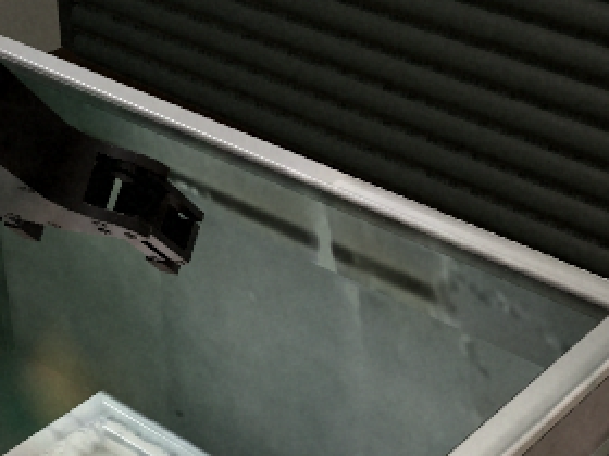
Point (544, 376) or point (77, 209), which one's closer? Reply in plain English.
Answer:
Point (77, 209) is the nearer one.
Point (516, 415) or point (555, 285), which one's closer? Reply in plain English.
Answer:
Point (516, 415) is the nearer one.
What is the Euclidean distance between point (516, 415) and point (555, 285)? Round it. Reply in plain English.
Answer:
Best guess: 4 in.
